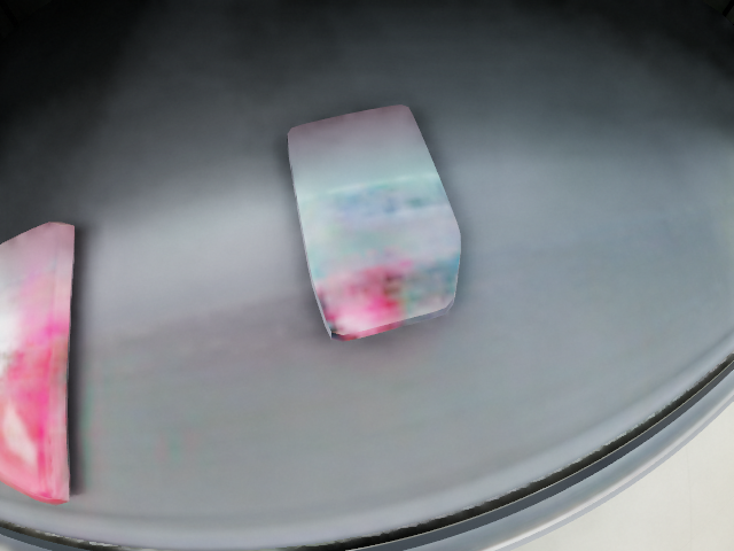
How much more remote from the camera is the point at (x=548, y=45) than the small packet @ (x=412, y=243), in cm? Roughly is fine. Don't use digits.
Five centimetres.
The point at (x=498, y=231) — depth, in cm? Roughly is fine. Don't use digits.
Nine centimetres.
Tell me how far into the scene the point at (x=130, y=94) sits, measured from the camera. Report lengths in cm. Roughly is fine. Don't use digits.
Eleven centimetres.
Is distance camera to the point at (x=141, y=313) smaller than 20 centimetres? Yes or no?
Yes.
